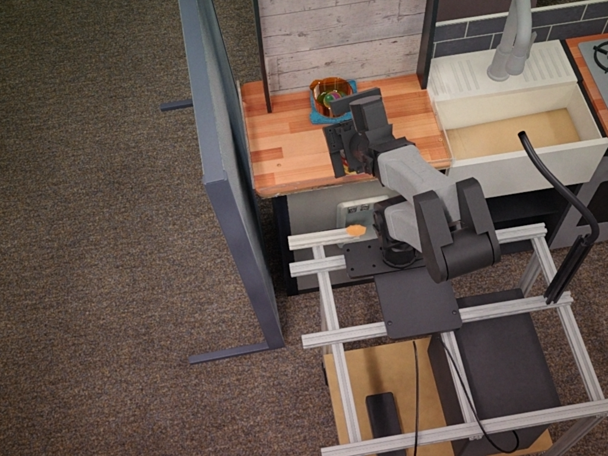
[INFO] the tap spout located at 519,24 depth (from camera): 1.33 meters
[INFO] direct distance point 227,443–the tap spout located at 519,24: 1.12 meters
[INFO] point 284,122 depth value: 1.54 meters
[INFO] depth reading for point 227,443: 1.73 meters
